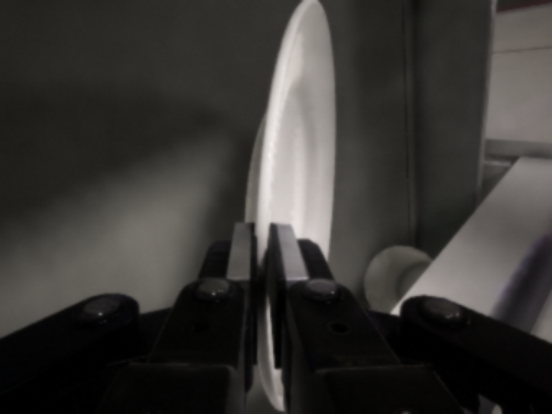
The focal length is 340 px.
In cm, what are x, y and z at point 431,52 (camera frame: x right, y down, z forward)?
(15.3, -15.3, 34.9)

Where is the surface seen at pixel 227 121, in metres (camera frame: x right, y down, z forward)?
(-0.032, -0.055, 0.218)

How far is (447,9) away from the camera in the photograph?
0.323 metres

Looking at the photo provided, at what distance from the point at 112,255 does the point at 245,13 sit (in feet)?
0.543

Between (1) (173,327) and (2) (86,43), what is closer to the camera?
(1) (173,327)

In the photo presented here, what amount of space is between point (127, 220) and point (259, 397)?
21.5 cm

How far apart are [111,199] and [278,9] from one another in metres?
0.164

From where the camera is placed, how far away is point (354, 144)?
32.3 centimetres

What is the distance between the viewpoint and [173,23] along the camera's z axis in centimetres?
17.9

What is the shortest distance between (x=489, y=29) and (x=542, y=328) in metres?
0.258

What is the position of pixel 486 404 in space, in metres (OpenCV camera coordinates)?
(0.104, 0.098, 0.176)

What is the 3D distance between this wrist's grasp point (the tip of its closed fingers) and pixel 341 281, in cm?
27.2

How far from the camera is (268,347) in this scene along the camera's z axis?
9.9 cm

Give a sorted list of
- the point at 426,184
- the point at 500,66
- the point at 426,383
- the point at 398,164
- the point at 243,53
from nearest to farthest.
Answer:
the point at 426,383 < the point at 243,53 < the point at 398,164 < the point at 426,184 < the point at 500,66

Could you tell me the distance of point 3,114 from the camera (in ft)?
0.448

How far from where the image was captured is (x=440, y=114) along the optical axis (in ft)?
1.223

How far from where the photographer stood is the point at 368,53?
30.8 cm

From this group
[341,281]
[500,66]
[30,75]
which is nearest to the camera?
[30,75]

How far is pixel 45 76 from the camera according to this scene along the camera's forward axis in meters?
0.144

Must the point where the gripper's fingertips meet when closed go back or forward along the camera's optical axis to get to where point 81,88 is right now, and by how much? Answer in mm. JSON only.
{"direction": "forward", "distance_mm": 49}

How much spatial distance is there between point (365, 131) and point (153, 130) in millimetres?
215

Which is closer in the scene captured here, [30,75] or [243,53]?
[30,75]

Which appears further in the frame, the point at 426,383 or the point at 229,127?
the point at 229,127

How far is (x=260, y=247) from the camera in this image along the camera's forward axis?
9.0 centimetres

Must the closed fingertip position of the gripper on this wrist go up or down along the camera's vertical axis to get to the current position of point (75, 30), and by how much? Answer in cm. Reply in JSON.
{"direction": "up", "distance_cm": 9.5}

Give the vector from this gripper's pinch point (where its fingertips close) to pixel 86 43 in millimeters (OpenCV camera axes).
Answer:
(-84, -91, 47)

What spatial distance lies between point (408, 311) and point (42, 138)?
0.165m
